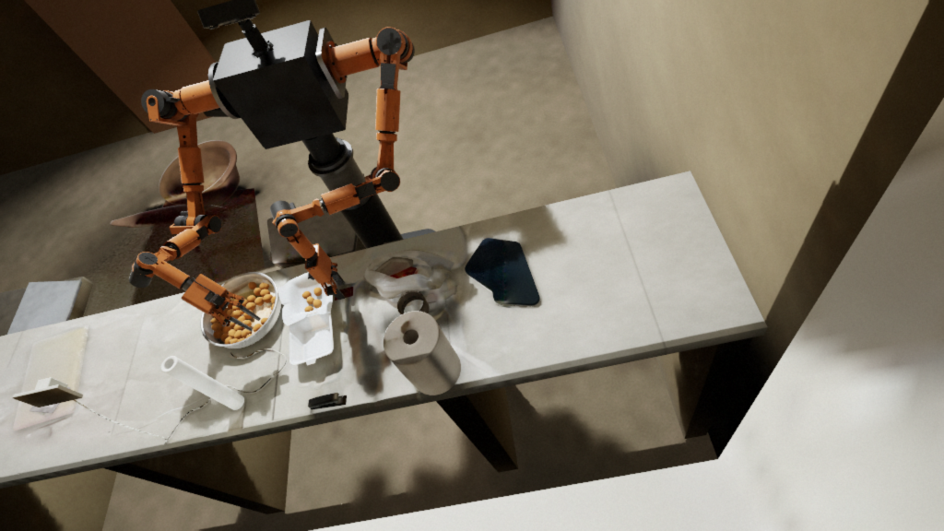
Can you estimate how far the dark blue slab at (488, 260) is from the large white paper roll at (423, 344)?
Roughly 1.4 ft in a straight line.

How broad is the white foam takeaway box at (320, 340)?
It's about 0.4 ft across.

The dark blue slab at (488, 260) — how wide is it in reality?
Somewhere near 0.5 ft.

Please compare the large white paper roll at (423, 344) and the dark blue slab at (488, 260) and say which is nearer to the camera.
It's the large white paper roll.

